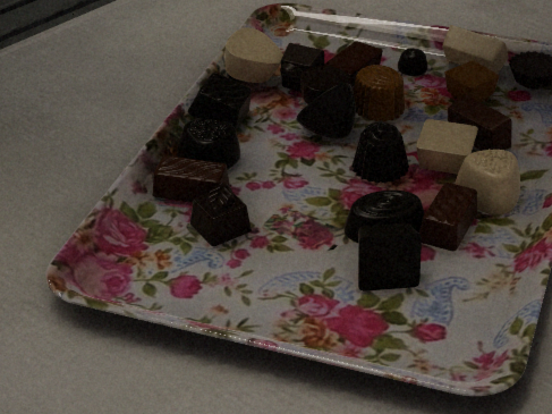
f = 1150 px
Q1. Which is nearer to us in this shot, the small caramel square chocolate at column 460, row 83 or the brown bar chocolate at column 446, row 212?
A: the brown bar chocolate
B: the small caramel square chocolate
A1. A

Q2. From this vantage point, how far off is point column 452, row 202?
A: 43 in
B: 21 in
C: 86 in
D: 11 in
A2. B

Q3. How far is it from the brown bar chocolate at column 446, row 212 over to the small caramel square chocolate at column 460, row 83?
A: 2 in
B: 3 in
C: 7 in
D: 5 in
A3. D

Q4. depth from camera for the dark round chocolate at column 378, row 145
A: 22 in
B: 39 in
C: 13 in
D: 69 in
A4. A

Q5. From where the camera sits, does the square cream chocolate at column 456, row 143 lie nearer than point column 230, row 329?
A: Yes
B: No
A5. B

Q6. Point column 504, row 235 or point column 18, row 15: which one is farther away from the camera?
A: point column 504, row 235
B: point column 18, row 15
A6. B

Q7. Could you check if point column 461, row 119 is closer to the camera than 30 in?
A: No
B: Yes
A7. B

